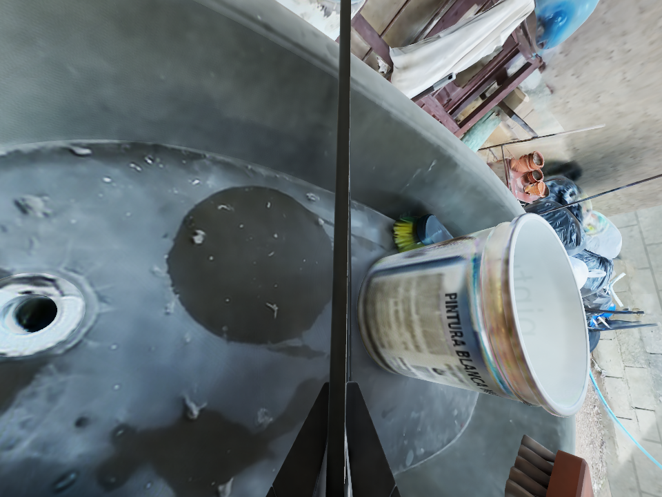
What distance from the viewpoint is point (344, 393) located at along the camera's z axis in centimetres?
7.5

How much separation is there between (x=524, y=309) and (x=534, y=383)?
169 mm

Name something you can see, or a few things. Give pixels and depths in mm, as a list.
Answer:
- white plastic bucket [502,310]: 198 mm
- terracotta pots [527,160]: 1336 mm

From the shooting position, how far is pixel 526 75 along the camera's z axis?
48.84 inches

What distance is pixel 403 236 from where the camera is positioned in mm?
404

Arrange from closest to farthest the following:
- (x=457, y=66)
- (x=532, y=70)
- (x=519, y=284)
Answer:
(x=519, y=284) < (x=457, y=66) < (x=532, y=70)

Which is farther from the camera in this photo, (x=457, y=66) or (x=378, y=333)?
(x=457, y=66)

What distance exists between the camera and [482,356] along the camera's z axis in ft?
0.706

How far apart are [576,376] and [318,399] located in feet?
0.985

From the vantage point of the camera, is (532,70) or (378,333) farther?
(532,70)

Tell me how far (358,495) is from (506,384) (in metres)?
0.207

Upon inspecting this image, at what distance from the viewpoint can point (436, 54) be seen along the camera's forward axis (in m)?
1.029

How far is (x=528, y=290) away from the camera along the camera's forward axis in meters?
0.321

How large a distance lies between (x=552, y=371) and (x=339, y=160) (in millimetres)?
326

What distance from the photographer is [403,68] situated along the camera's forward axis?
1130 mm

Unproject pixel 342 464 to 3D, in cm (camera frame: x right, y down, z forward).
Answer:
(0.3, 5.5, 7.0)

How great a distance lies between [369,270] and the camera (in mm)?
367

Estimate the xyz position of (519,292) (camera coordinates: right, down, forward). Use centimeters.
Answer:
(23.8, 5.6, 32.9)
